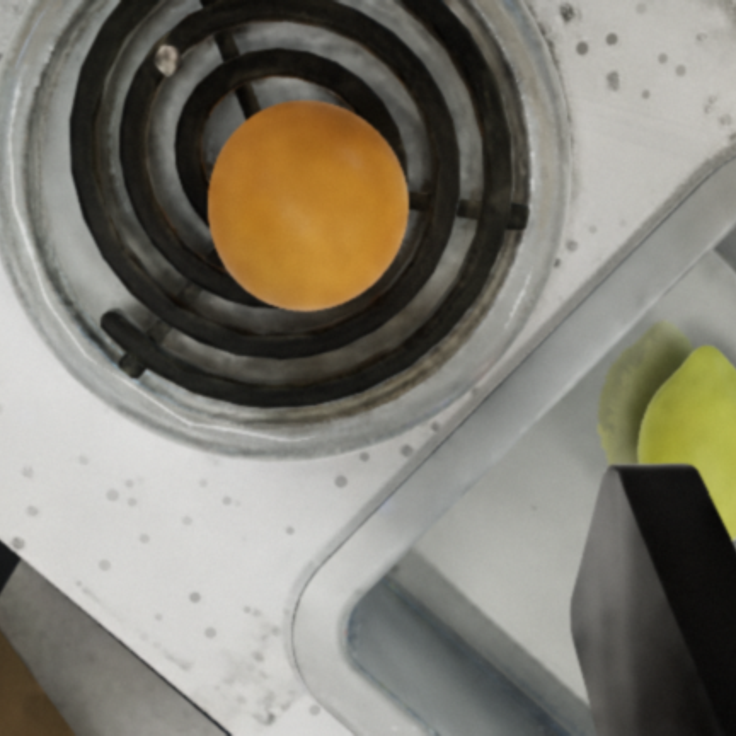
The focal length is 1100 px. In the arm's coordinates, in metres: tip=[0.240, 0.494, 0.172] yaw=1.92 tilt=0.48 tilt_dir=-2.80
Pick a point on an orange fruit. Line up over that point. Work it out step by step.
Orange fruit: at (287, 188)
Spot straight below the gripper: (231, 293)
Offset right in the picture ≈ 0.012 m
Offset up in the picture ≈ 0.024 m
Picture right, in the arm's axes = (cos(yaw), sin(yaw)) = (cos(1.92), sin(1.92)) = (-0.342, 0.940)
Picture up, in the arm's axes = (-sin(yaw), cos(yaw)) = (-0.940, -0.342)
Move = offset right × picture right + offset up × picture up = 0.012 × (-0.342, 0.940) + 0.024 × (-0.940, -0.342) = (-0.027, 0.003) m
Goal = tip + move = (0.240, 0.494) + (-0.027, 0.003) = (0.213, 0.497) m
Length of the move = √((-0.027)² + 0.003²) = 0.027 m
Lined up before the move (within 0.02 m)? 0.027 ≥ 0.02, so no
